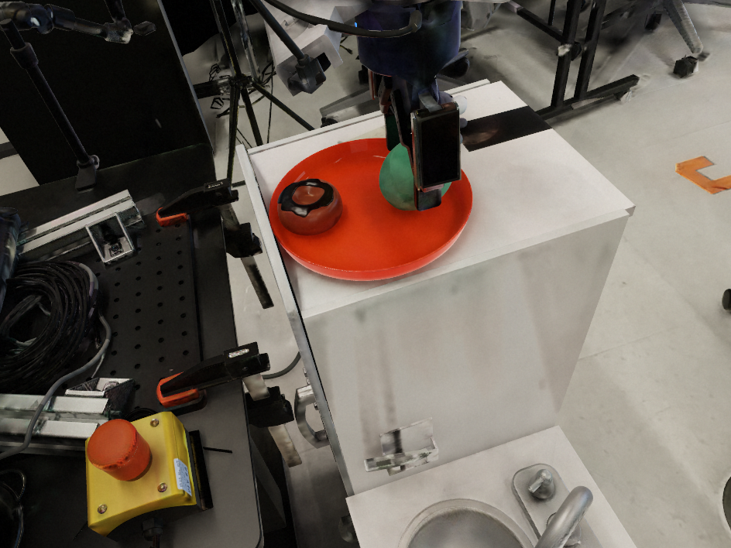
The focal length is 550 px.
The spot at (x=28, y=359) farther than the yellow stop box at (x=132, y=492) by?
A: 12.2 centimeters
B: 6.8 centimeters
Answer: A: 12.2 centimeters
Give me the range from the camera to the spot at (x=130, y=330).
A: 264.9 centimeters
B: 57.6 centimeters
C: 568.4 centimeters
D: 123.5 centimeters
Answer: B: 57.6 centimeters
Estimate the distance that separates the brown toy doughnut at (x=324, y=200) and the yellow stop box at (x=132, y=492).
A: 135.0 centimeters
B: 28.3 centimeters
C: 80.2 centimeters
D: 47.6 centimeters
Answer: B: 28.3 centimeters
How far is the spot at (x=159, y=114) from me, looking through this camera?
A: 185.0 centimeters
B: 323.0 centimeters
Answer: A: 185.0 centimeters
